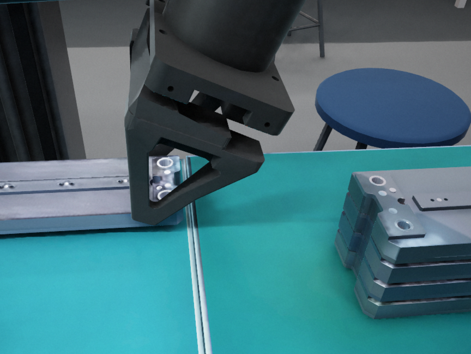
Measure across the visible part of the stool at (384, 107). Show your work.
Actual size ≈ 31.6 cm
Edge pixels: (316, 110), (466, 104)
Apparent size = √((466 − 316)² + (110 − 104)²) = 150 px
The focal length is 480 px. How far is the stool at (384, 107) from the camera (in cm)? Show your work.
Distance = focal length × actual size ÷ apparent size = 480 × 31.6 ÷ 150 = 101.1 cm
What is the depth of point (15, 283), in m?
0.248
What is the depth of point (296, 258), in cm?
26.6
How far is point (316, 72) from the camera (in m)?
2.144
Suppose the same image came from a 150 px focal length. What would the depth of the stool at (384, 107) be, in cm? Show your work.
Distance = focal length × actual size ÷ apparent size = 150 × 31.6 ÷ 150 = 31.6 cm
